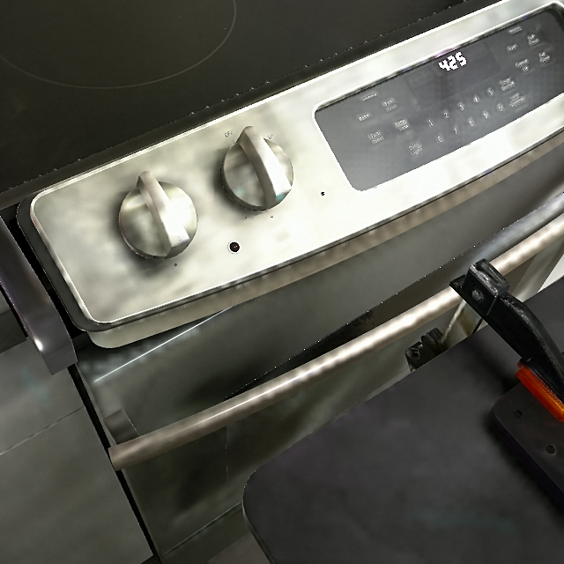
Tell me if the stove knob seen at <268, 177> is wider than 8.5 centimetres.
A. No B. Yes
A
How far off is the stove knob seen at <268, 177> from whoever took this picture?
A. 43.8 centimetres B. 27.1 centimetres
A
